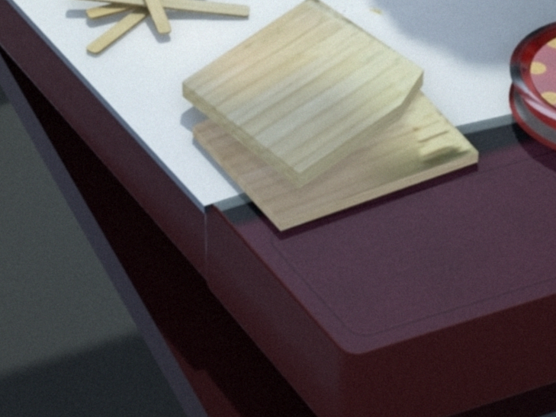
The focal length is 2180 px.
<question>Can you tell how far the red ribbon spool at column 554, row 84 is from the camera? Tell me briefly.</question>
<answer>Looks like 1.25m.</answer>
<question>Can you tell how far the tan popsicle stick at column 221, row 10 is from the camera? Tell me briefly.</question>
<answer>Looks like 1.33m.</answer>
<question>Can you tell how far the wooden panel at column 313, row 52 is from the camera? Tell me briefly.</question>
<answer>Looks like 1.28m.</answer>
